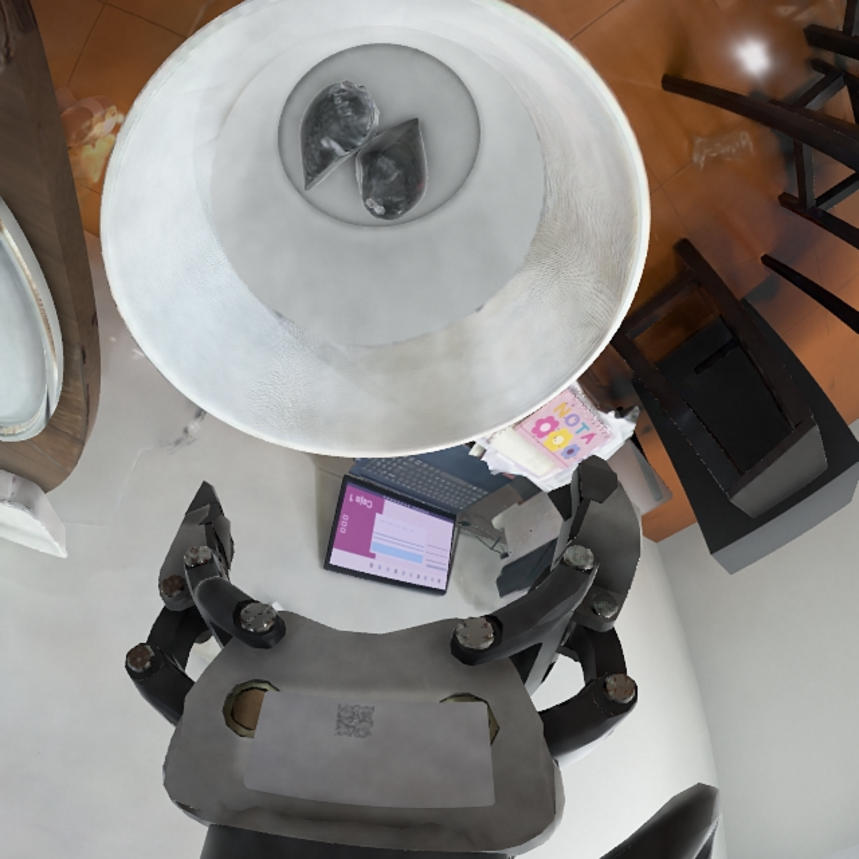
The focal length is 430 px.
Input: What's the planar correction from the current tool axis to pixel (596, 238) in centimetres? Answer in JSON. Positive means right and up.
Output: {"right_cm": 12.3, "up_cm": 8.8}
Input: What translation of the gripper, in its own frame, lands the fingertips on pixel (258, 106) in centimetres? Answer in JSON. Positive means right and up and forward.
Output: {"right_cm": -14.7, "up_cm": 22.0, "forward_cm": 27.7}
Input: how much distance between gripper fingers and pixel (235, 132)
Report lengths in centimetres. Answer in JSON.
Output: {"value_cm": 34.1}
